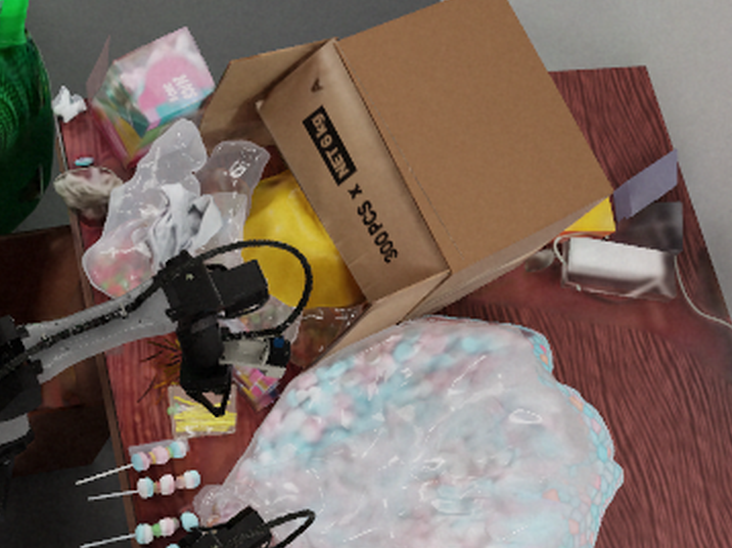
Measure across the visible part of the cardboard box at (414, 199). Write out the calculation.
True size ≈ 46.6 cm
Endpoints: (341, 39), (460, 298)
Size in the image = √((460 − 341)² + (298 − 39)²) = 285 px
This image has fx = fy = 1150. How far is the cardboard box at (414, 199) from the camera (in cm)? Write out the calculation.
Depth = focal length × true size / size in the image = 1150 × 46.6 / 285 = 188.0 cm
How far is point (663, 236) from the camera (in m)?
2.215
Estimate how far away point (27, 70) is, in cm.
221.2
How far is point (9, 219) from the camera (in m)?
2.357
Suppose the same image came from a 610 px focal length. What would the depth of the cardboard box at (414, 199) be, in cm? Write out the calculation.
Depth = focal length × true size / size in the image = 610 × 46.6 / 285 = 99.7 cm
